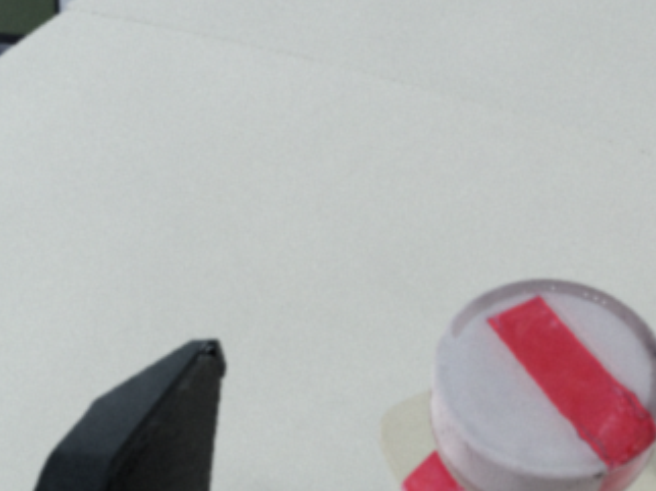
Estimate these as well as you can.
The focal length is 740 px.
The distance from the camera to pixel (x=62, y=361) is 0.349 m.
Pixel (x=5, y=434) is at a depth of 0.324 m.
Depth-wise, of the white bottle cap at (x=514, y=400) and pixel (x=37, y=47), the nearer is the white bottle cap at (x=514, y=400).
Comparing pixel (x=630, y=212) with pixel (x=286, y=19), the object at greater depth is pixel (x=286, y=19).
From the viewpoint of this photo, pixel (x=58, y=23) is 0.624 m away.
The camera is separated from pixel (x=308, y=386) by 0.314 m.
